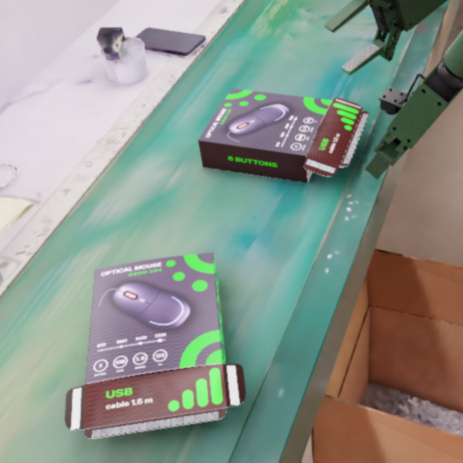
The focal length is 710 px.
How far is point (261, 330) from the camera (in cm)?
91.2
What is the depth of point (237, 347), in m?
0.89
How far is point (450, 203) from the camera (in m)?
2.20
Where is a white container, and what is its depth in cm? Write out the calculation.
Location: (134, 70)
Edges: (106, 67), (145, 55)
Apparent size = √((145 − 106)² + (67 − 55)²) = 41 px
Real size ≈ 7.9 cm
Distance = focal length × real size ÷ apparent size = 710 × 7.9 ÷ 41 = 136.8 cm
